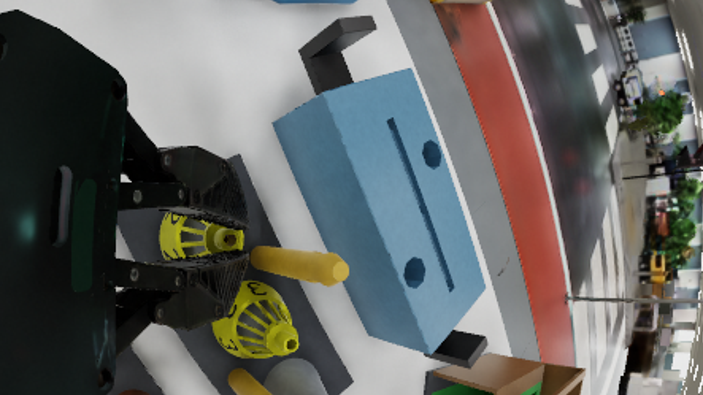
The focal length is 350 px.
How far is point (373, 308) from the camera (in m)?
0.326
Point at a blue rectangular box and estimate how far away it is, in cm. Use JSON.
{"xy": [384, 140], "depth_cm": 27.8}
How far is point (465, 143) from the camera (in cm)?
194.3
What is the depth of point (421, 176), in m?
0.303
